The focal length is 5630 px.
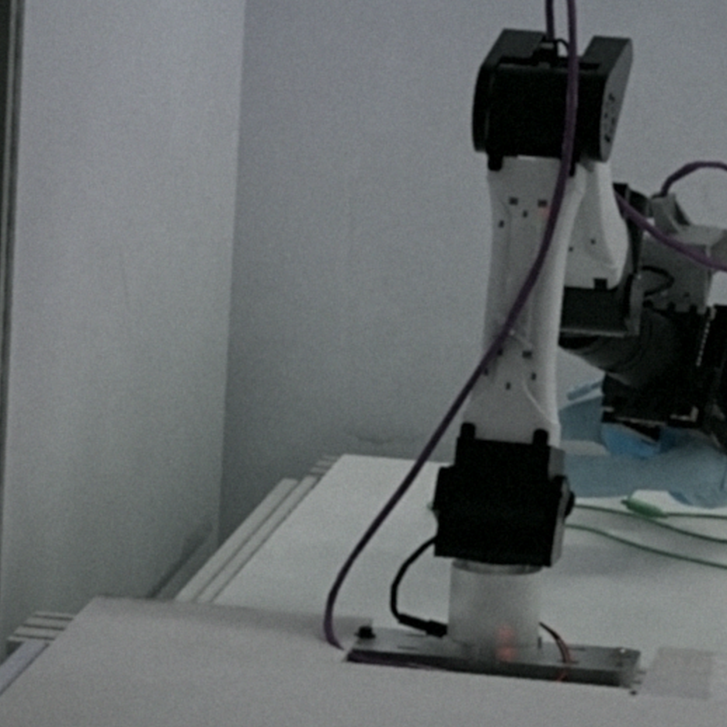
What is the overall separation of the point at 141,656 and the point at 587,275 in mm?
481

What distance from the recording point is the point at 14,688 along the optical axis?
3665 millimetres

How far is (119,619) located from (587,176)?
456 mm

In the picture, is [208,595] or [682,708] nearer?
[682,708]

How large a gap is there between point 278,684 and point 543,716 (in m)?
0.181

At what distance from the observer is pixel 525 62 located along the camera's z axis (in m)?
3.880

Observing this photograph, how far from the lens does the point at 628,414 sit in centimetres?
422.2

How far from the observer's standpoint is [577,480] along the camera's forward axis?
4.238 meters

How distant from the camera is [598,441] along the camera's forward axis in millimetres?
4410

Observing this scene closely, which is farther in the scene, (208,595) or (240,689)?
(208,595)

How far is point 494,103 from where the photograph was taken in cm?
384.3

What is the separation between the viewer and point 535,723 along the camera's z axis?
364.8 centimetres

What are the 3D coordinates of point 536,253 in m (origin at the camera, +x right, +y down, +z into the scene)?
(0.118, -0.075, 3.834)

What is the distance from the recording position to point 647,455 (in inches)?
172.16

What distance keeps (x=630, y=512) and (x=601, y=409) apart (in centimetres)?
9.3

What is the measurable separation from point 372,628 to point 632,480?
1.414ft

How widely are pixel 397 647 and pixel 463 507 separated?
0.107 m

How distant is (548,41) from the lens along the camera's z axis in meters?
3.927

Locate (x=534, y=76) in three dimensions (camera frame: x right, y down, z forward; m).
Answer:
(0.117, -0.196, 3.849)

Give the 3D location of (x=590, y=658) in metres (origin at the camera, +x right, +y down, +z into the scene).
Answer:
(0.154, 0.201, 3.834)
